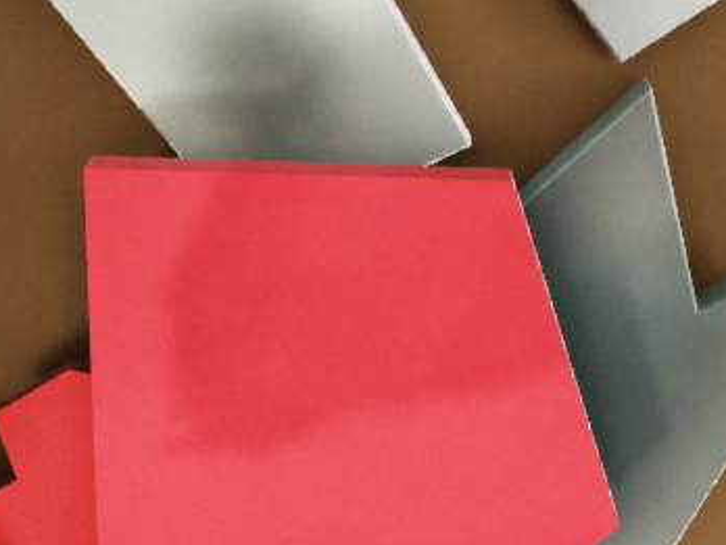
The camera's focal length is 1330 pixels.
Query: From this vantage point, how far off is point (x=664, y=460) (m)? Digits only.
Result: 0.125
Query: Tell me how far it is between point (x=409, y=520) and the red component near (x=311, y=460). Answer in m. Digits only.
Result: 0.011
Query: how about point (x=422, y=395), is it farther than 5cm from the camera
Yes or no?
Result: Yes.
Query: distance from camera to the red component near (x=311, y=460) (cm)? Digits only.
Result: 11.7
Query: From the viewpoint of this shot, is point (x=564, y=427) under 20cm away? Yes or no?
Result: Yes.
